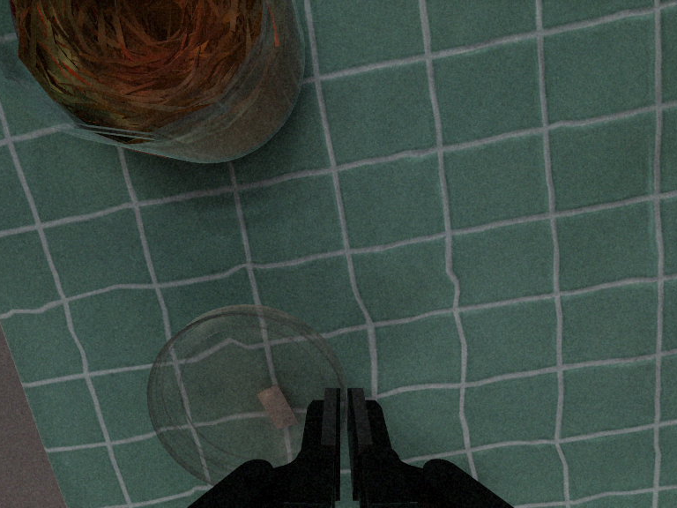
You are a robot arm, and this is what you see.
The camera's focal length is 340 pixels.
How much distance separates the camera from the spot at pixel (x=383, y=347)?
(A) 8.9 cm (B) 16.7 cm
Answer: B
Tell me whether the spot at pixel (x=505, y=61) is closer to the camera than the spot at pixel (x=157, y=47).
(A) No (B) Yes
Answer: A
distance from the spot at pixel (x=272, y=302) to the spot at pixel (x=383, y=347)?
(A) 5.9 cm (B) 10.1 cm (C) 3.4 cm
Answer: A
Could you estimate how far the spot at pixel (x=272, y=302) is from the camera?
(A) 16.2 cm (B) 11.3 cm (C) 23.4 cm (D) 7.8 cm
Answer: A
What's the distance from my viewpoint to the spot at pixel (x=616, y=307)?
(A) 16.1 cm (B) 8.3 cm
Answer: A
